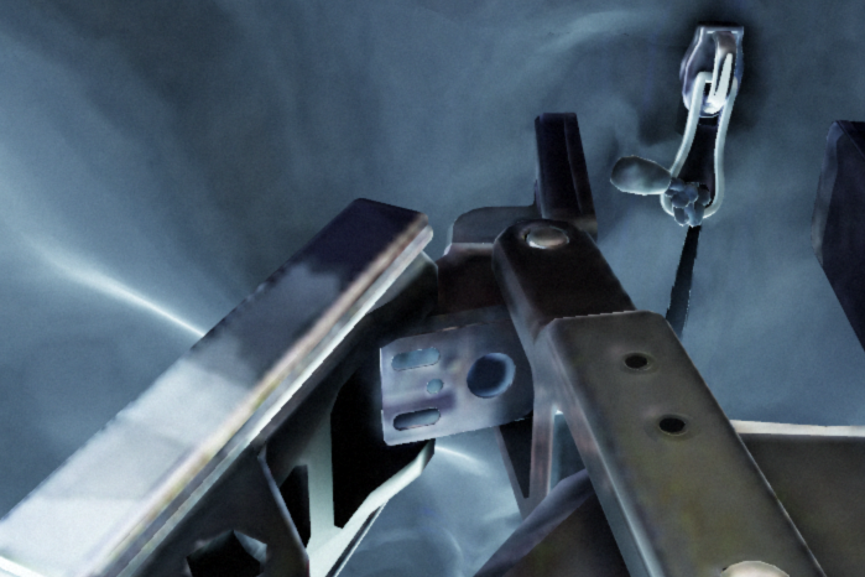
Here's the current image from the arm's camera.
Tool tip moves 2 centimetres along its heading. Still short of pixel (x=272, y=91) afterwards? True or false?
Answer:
false
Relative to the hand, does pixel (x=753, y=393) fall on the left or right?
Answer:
right
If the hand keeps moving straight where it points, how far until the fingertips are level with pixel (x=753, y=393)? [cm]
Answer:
around 2.1 centimetres
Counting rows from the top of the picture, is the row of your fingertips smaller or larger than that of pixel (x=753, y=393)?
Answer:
smaller
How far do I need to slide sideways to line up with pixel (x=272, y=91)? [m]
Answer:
0.069 metres to the left
